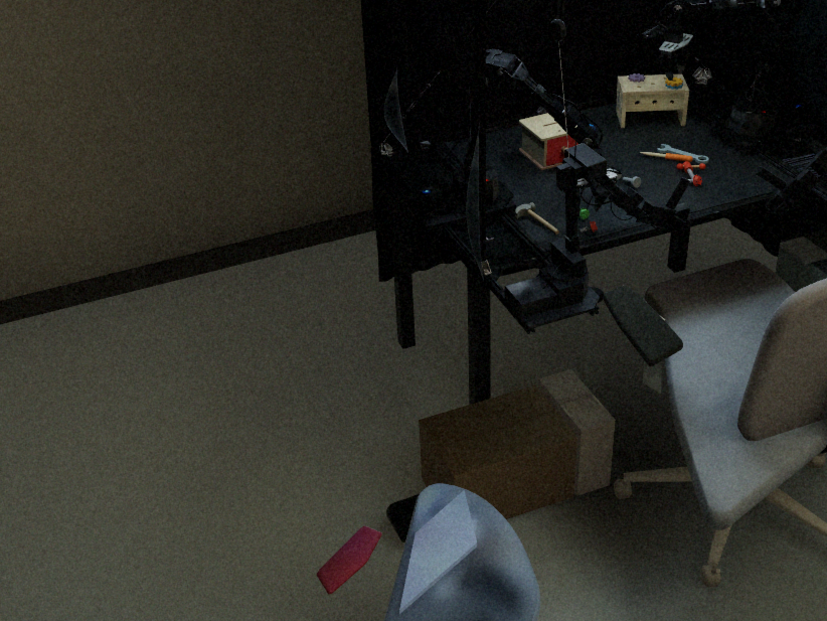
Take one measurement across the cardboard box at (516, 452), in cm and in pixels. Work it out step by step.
Actual size ~ 48.0 cm
Edge pixels: (423, 481), (576, 435)
Size in pixels = sqrt((576 - 423)**2 + (481 - 435)**2) = 160 px
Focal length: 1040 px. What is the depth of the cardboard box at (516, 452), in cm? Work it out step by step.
Depth = focal length * actual size / size in pixels = 1040 * 48.0 / 160 = 312.0 cm
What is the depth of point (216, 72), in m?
3.859
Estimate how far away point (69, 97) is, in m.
3.722
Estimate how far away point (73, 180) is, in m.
3.885
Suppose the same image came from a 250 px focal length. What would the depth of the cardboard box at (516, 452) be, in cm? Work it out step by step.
Depth = focal length * actual size / size in pixels = 250 * 48.0 / 160 = 75.0 cm
